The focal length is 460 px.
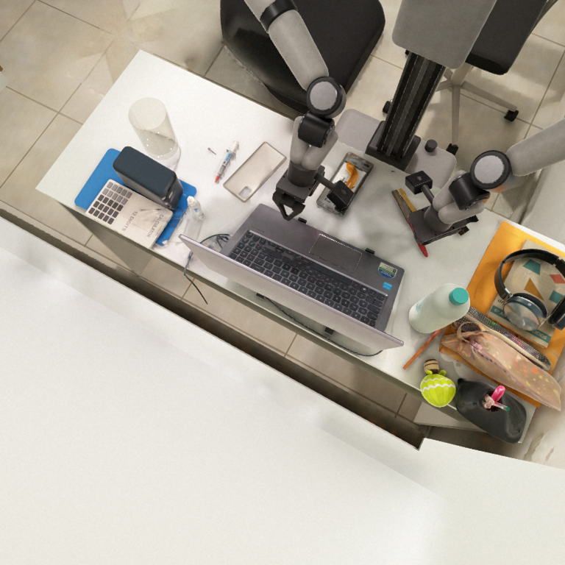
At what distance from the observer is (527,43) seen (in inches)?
80.75

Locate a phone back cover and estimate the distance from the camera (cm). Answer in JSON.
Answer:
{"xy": [256, 167], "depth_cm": 108.0}

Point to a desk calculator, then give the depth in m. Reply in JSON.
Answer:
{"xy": [148, 217], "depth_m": 1.032}

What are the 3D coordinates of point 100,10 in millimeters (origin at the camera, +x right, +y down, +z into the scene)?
(-835, -1246, 2102)

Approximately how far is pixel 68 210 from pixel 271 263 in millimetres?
601

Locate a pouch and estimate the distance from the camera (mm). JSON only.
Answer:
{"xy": [513, 374], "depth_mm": 872}

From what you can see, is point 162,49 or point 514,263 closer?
point 514,263

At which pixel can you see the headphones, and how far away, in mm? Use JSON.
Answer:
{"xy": [528, 310], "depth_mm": 901}

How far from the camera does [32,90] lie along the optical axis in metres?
1.990

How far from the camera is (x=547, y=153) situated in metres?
0.704

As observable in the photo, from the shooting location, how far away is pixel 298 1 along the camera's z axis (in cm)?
191.0

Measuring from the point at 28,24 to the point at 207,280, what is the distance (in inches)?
67.65

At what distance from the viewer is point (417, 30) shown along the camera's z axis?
0.953 meters

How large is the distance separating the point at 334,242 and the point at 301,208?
142 mm

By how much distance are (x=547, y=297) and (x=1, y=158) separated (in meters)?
2.040

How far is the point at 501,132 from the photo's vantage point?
1932 mm

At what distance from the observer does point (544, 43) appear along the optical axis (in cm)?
205.0

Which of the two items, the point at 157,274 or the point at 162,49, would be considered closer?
the point at 157,274

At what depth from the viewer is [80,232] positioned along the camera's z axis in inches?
71.52

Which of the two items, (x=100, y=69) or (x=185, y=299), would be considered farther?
(x=100, y=69)

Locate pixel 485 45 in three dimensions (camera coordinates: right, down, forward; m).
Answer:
(0.666, -0.774, 1.501)

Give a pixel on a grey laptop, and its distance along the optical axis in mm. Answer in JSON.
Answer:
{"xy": [301, 274], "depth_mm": 927}
